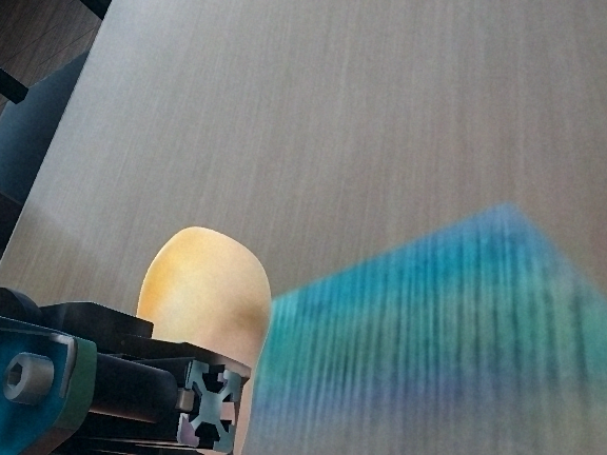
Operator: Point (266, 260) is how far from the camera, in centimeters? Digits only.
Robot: 25.8
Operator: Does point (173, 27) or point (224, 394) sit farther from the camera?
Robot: point (173, 27)
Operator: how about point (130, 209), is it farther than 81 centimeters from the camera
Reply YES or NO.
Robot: NO
